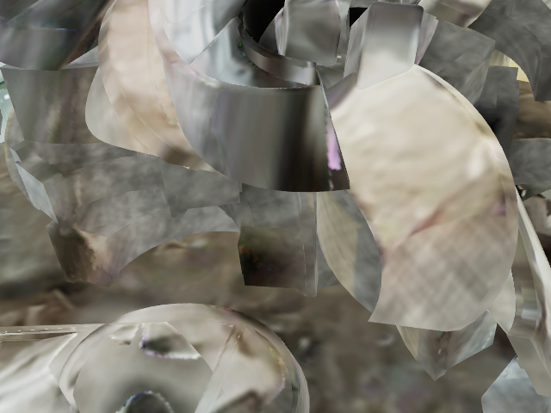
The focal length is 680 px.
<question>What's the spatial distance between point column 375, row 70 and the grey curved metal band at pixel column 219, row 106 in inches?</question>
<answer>1.8</answer>
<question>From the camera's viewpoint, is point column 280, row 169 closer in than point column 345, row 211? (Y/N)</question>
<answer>Y</answer>
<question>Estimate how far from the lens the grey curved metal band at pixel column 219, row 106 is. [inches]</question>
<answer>7.1</answer>
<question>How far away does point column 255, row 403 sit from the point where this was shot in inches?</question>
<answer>8.2</answer>
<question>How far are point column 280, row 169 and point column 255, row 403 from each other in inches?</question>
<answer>3.1</answer>
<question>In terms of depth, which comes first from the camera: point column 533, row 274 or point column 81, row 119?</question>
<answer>point column 533, row 274</answer>
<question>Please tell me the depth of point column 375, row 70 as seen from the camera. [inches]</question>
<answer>7.6</answer>
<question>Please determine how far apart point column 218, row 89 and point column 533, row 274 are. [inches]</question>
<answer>4.3</answer>
